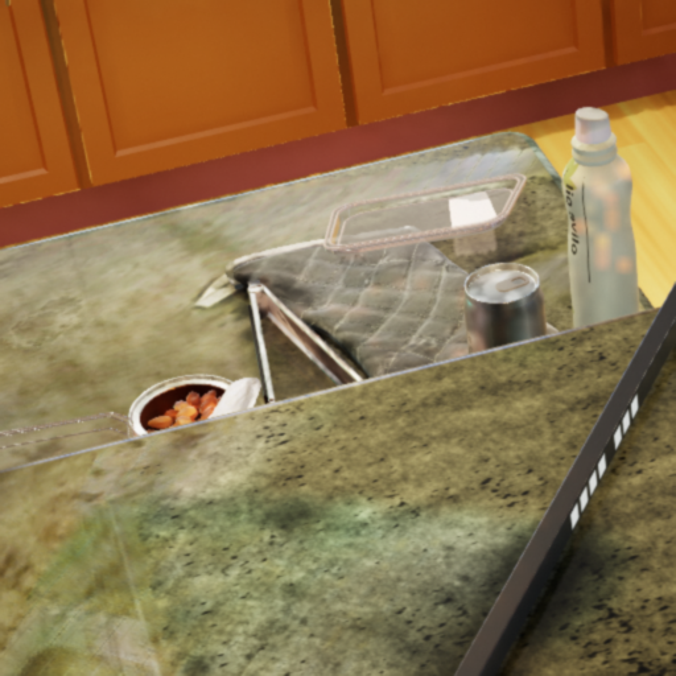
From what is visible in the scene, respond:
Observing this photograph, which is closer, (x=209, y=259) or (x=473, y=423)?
(x=473, y=423)

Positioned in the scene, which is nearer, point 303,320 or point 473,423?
point 473,423

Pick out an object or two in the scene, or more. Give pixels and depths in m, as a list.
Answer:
- clear plastic lid (485, 214): 1.933 m
- bottle (601, 168): 1.687 m

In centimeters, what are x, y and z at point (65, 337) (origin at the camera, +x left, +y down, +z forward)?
(22.3, -0.1, 190.1)

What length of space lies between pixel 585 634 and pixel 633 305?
0.526m

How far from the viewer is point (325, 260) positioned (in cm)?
193.4

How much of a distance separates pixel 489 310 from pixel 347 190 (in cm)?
48.4

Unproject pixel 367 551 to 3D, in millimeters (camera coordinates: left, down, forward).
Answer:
(-17, 124, 1351)

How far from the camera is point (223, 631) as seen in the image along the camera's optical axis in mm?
1306

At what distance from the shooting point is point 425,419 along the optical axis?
145.3cm

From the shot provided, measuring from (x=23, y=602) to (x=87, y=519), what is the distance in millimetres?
80

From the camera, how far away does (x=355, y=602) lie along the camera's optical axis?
1314 millimetres

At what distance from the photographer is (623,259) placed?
1.725 meters

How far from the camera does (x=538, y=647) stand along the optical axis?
1264 mm

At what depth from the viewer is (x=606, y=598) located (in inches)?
50.81

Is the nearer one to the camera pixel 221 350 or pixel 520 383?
pixel 520 383

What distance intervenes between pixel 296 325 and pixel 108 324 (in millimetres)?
170

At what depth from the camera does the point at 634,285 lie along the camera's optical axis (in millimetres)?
1746
